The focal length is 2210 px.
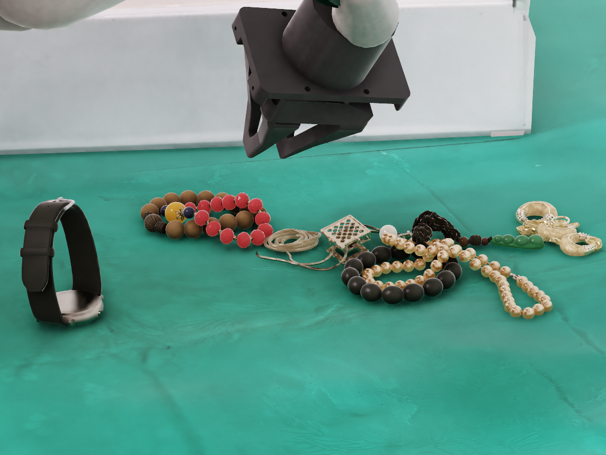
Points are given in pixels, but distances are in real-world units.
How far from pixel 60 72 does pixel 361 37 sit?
0.32 meters

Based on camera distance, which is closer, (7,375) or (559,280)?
(7,375)

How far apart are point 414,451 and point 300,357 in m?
0.13

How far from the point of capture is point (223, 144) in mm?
1561

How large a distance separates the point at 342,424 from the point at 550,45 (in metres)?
0.66

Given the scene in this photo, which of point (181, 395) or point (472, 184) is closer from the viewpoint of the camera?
point (181, 395)

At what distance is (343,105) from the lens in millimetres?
1339

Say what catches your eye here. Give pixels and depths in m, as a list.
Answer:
- red bead bracelet (177, 212): 1.422 m
- green pendant jewellery (429, 224): 1.397 m
- black strap wristwatch (35, 281): 1.277 m
- black bead bracelet (455, 274): 1.346 m
- metal pendant necklace (361, 235): 1.387 m
- gold jewellery (566, 238): 1.389 m

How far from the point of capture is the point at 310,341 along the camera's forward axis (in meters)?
1.28

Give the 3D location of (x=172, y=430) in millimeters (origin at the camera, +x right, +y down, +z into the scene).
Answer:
(-69, 108, 1172)

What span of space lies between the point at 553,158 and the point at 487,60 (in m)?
0.08

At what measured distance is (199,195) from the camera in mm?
1462

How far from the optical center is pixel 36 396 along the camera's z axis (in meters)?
1.22

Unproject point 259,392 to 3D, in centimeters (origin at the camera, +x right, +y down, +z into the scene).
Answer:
(-2.4, 9.1, 121.2)

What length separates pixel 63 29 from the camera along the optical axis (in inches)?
59.78

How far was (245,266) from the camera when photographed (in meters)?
1.38

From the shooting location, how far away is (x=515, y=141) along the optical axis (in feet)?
5.12

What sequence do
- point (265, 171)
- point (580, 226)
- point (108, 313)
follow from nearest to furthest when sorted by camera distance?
point (108, 313) < point (580, 226) < point (265, 171)
